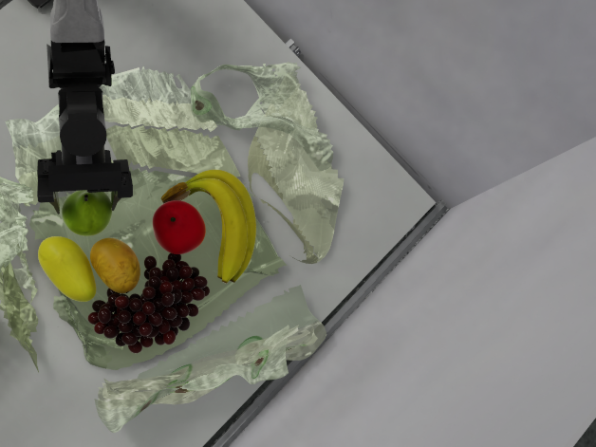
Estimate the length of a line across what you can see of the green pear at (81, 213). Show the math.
Actual size ≈ 7.1 cm
Endpoints: (61, 213), (111, 213)
Size in pixels = 111 - 61 = 50 px
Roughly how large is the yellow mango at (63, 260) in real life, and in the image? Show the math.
Actual size ≈ 10.8 cm
Endpoints: (48, 238), (90, 300)
Size in pixels = √((90 - 48)² + (300 - 238)²) = 75 px
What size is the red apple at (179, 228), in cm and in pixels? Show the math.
Actual size ≈ 8.2 cm
Endpoints: (166, 202), (190, 251)
Size in pixels = √((190 - 166)² + (251 - 202)²) = 55 px
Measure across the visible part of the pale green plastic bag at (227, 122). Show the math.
Actual size ≈ 38.0 cm
Endpoints: (132, 69), (342, 186)
Size in pixels = √((342 - 132)² + (186 - 69)²) = 240 px
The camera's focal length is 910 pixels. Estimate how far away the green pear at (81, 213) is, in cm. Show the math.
Distance = focal length × actual size / size in pixels = 910 × 7.1 / 50 = 129.2 cm
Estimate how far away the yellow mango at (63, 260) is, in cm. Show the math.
Distance = focal length × actual size / size in pixels = 910 × 10.8 / 75 = 131.0 cm
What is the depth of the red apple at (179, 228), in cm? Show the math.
Distance = focal length × actual size / size in pixels = 910 × 8.2 / 55 = 135.7 cm
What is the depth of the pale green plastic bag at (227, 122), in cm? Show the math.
Distance = focal length × actual size / size in pixels = 910 × 38.0 / 240 = 144.1 cm
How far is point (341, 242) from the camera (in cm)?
146.4
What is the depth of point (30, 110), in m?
1.39
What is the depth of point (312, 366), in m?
1.35
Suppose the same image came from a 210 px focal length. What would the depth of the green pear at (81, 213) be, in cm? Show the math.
Distance = focal length × actual size / size in pixels = 210 × 7.1 / 50 = 29.8 cm
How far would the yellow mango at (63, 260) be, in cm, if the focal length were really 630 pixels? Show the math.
Distance = focal length × actual size / size in pixels = 630 × 10.8 / 75 = 90.7 cm
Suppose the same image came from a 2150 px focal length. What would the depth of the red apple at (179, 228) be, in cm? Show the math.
Distance = focal length × actual size / size in pixels = 2150 × 8.2 / 55 = 320.5 cm
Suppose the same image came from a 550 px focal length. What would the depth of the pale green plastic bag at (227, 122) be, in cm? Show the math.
Distance = focal length × actual size / size in pixels = 550 × 38.0 / 240 = 87.1 cm
